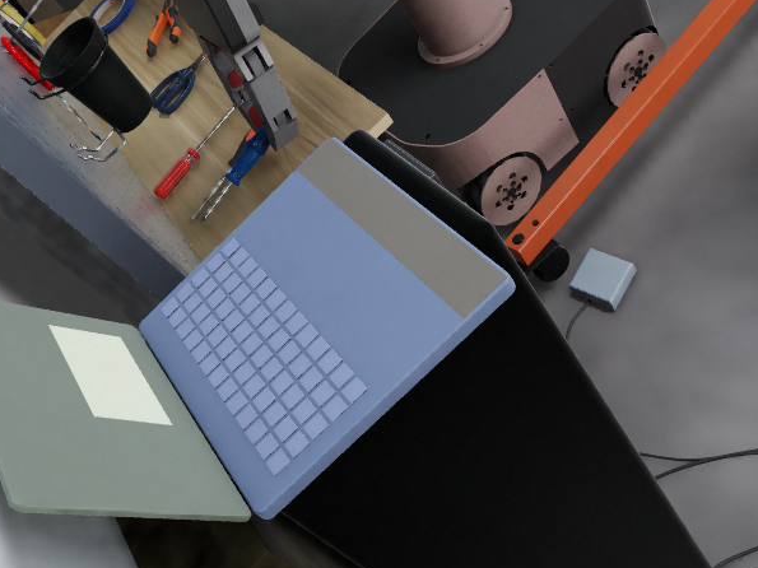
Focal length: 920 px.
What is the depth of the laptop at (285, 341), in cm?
72.0
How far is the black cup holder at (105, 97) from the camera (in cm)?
115.0
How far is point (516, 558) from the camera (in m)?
0.982
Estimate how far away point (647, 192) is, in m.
1.677
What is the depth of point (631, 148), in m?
1.746
